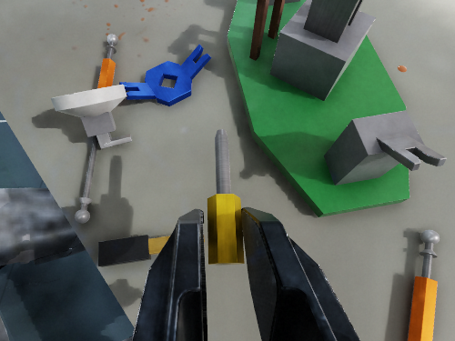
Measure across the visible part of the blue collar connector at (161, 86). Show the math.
Actual span ≈ 6.2 cm
Endpoints: (132, 100), (204, 66)
Apparent span = √((204 - 132)² + (100 - 66)²) = 80 px
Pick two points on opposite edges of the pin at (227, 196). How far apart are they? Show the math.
Actual span ≈ 1.2 cm
Endpoints: (208, 197), (238, 196)
Apparent span = √((238 - 208)² + (197 - 196)²) = 30 px
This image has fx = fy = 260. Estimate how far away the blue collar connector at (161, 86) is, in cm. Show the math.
Distance from the camera = focal length × actual span / apparent span = 260 × 6.2 / 80 = 20.1 cm
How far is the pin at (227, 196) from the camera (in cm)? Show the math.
Distance from the camera = focal length × actual span / apparent span = 260 × 1.2 / 30 = 10.4 cm
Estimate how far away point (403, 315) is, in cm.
15.1
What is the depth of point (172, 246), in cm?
7.8
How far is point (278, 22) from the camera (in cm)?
20.5
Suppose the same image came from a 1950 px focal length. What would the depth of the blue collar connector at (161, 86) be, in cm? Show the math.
Distance from the camera = focal length × actual span / apparent span = 1950 × 6.2 / 80 = 151.1 cm
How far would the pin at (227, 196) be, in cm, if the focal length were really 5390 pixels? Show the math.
Distance from the camera = focal length × actual span / apparent span = 5390 × 1.2 / 30 = 215.6 cm
